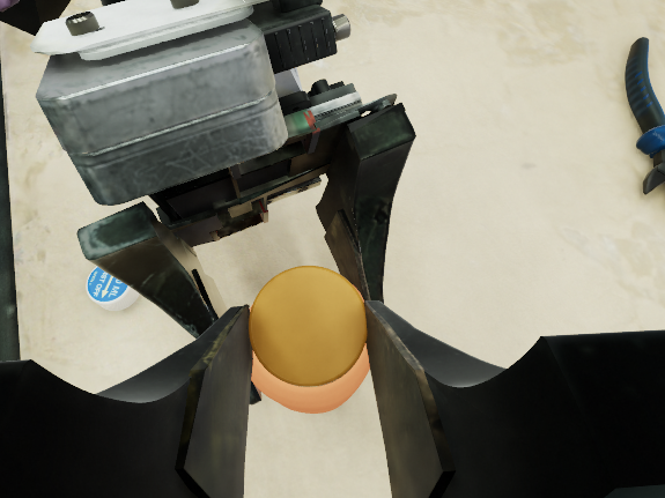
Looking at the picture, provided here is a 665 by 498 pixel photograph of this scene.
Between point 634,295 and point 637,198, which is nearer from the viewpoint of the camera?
point 634,295

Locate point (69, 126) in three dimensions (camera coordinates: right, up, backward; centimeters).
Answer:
(-4.5, 2.1, -7.6)

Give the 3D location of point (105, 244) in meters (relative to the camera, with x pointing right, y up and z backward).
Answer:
(-0.065, 0.001, -0.130)

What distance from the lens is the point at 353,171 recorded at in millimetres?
156

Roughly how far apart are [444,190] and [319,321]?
0.210 metres

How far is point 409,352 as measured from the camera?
0.097 metres

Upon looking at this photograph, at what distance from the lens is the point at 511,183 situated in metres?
0.333

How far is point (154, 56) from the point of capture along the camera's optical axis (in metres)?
0.081

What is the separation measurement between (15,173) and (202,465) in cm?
33.3

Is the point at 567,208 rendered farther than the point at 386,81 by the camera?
No

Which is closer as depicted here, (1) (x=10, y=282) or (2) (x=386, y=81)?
(1) (x=10, y=282)

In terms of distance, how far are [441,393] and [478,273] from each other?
245 mm

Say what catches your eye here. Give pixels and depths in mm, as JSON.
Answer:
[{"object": "orange bottle cap", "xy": [312, 328], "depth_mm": 149}]

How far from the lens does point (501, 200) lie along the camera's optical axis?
0.327m

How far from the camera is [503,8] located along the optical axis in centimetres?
39.8

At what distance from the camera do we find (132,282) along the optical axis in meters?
0.151

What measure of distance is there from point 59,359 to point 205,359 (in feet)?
0.784

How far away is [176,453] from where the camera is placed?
3.08 inches
